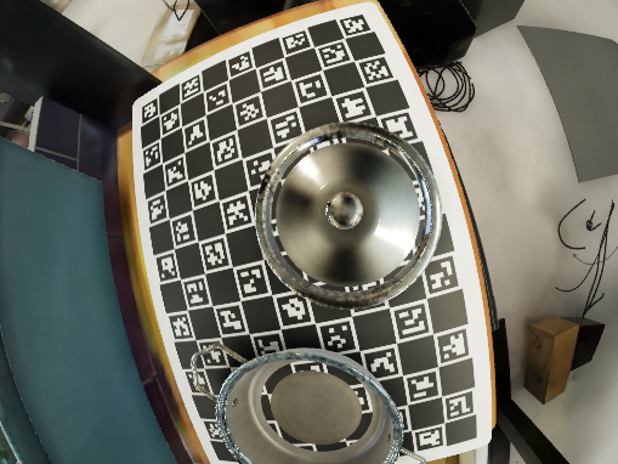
Which of the brown box @ (x=549, y=372) or point (x=222, y=194) is the shorter distance from the camera? -> Point (x=222, y=194)
How far are the dark rectangular box @ (x=589, y=329) and point (x=131, y=392) from each other? I need it in mm. -> 993 mm
Which of the two, the dark rectangular box @ (x=589, y=329) or the steel lid @ (x=364, y=205), is further from the camera? -> The dark rectangular box
